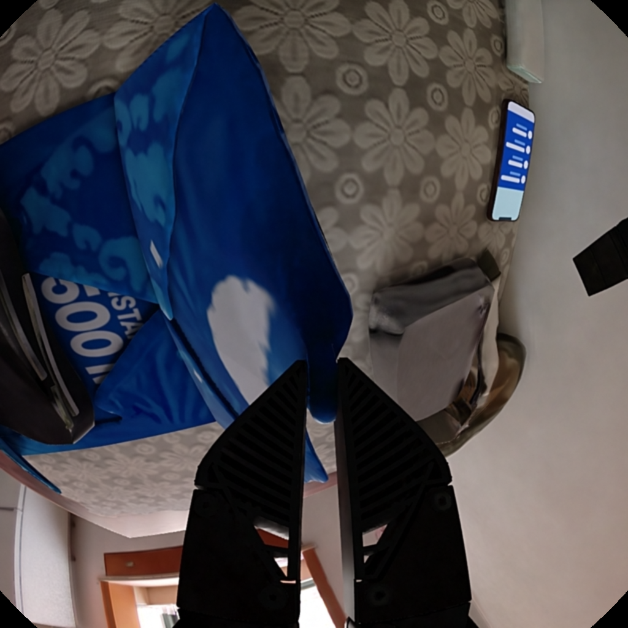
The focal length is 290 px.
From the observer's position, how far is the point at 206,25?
6.2 centimetres

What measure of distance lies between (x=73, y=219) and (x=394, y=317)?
0.991 ft

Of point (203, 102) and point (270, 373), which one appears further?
point (270, 373)

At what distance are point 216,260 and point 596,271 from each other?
0.206m

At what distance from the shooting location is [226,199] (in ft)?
0.337

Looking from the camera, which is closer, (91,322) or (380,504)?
(380,504)

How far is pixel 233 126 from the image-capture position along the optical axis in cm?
8.1

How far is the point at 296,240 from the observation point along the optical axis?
0.277 feet

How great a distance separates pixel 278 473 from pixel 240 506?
13 millimetres

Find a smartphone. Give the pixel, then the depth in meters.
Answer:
(507, 156), 0.265 meters

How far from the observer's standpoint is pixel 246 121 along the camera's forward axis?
77 mm

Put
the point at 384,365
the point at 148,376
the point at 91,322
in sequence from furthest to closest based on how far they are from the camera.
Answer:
the point at 384,365 > the point at 148,376 > the point at 91,322

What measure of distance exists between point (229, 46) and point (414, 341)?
293 mm

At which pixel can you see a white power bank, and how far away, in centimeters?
(520, 64), 17.9 centimeters

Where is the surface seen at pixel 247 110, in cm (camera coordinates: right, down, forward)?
(-2.1, -6.5, 7.5)

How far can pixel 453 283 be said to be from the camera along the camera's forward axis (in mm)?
299

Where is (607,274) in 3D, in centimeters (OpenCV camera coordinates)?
(15.7, -2.1, 9.6)

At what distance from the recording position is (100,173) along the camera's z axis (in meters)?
0.151

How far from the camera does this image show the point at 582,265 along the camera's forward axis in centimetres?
11.7
